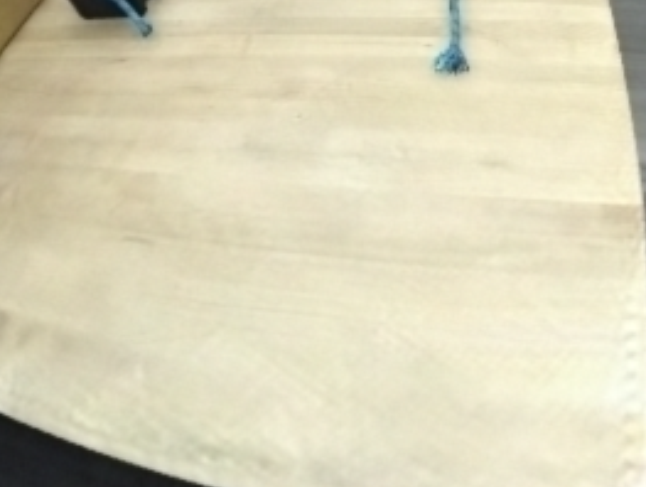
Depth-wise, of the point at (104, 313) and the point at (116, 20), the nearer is the point at (104, 313).
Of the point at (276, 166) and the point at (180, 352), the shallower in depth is the point at (180, 352).
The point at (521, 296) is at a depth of 525 mm.
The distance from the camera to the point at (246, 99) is 728 mm.
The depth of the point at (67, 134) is 760 mm.
